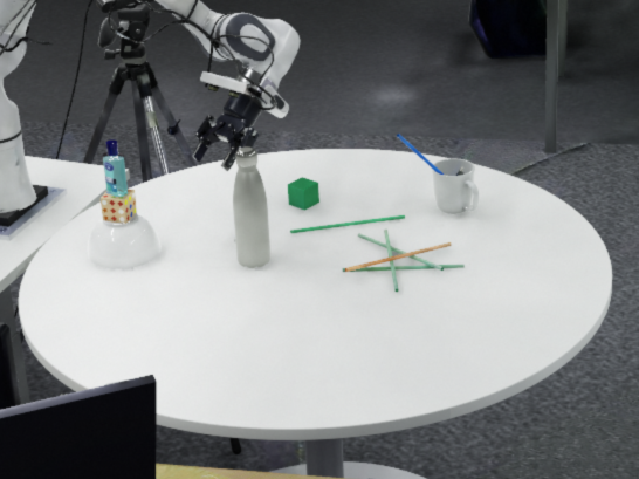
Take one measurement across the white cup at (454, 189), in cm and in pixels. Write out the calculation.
Physical size ~ 12.6 cm
Edges: (451, 158), (458, 214)
Size in the image = sqrt((458 - 451)**2 + (214 - 158)**2) = 56 px
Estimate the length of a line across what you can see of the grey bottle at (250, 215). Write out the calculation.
Physical size ~ 6.8 cm
Edges: (234, 216), (267, 214)
Size in the image = sqrt((267 - 234)**2 + (216 - 214)**2) = 33 px
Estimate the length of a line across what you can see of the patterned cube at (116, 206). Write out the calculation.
Physical size ~ 7.0 cm
Edges: (101, 209), (135, 204)
Size in the image = sqrt((135 - 101)**2 + (209 - 204)**2) = 34 px
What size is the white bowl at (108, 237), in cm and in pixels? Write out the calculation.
Physical size ~ 14.7 cm
Edges: (87, 248), (157, 236)
Size in the image = sqrt((157 - 87)**2 + (248 - 236)**2) = 71 px
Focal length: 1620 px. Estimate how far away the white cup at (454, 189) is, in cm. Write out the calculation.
Depth = focal length * physical size / size in the image = 1620 * 12.6 / 56 = 364.5 cm
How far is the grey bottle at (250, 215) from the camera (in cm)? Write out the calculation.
Depth = focal length * physical size / size in the image = 1620 * 6.8 / 33 = 333.8 cm
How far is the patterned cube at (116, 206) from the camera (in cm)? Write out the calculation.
Depth = focal length * physical size / size in the image = 1620 * 7.0 / 34 = 333.5 cm
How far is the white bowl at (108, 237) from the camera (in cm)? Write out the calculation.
Depth = focal length * physical size / size in the image = 1620 * 14.7 / 71 = 335.4 cm
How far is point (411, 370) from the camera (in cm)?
293.6
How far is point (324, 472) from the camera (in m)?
3.49
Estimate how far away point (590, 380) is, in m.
4.26
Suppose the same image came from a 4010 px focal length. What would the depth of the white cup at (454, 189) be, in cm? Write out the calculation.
Depth = focal length * physical size / size in the image = 4010 * 12.6 / 56 = 902.2 cm
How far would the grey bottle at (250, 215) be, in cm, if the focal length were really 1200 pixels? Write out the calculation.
Depth = focal length * physical size / size in the image = 1200 * 6.8 / 33 = 247.3 cm
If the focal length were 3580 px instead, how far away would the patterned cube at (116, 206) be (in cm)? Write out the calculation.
Depth = focal length * physical size / size in the image = 3580 * 7.0 / 34 = 737.1 cm
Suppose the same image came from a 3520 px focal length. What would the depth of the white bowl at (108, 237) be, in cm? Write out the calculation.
Depth = focal length * physical size / size in the image = 3520 * 14.7 / 71 = 728.8 cm
